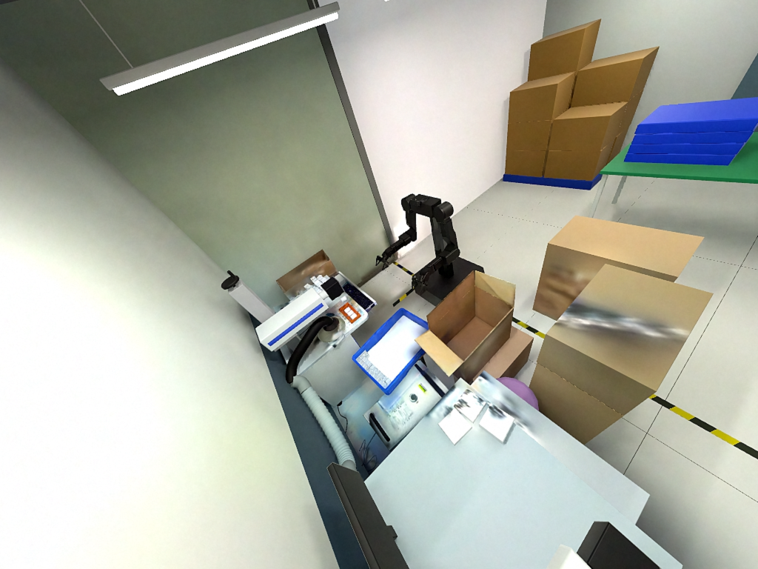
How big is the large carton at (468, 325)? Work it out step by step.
True span: about 68.7 cm
Edge pixels: (435, 362), (508, 282)
Apparent span = sqrt((508 - 435)^2 + (362 - 282)^2) = 108 px
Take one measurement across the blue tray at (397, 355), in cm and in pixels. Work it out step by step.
True span: about 41.1 cm
Edge pixels: (377, 330), (413, 365)
Apparent span = sqrt((413 - 377)^2 + (365 - 330)^2) = 50 px
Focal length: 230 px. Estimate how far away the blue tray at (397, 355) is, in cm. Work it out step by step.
Depth = focal length * true span / apparent span = 230 * 41.1 / 50 = 189.1 cm
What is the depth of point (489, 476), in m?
0.971
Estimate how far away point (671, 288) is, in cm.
100.1
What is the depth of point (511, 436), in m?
1.039
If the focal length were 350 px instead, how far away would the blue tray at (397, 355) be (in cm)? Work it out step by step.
Depth = focal length * true span / apparent span = 350 * 41.1 / 50 = 287.7 cm
